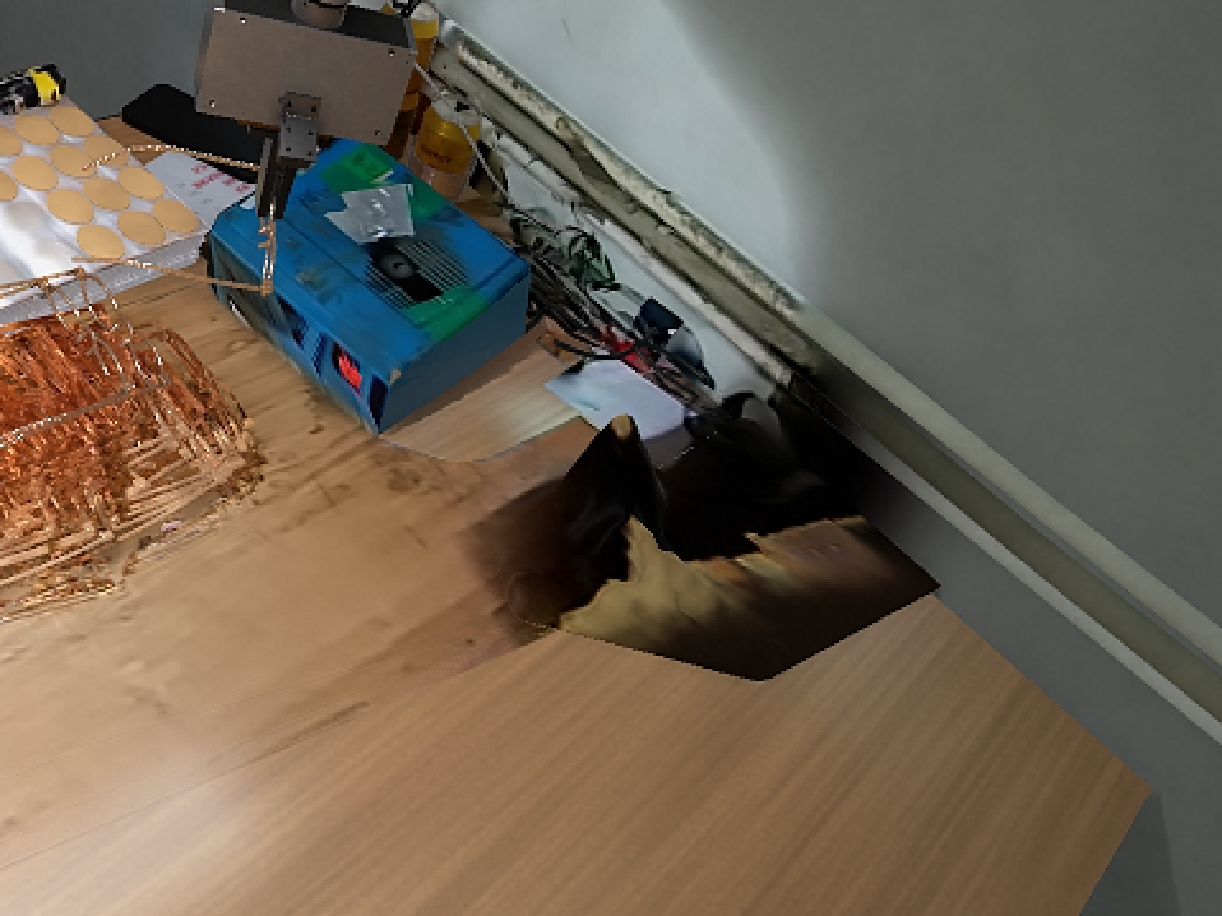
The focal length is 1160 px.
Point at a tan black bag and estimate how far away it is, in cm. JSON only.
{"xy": [720, 554], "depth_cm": 108.9}
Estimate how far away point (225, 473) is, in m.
0.94
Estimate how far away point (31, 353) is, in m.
0.94
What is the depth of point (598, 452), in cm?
103.6
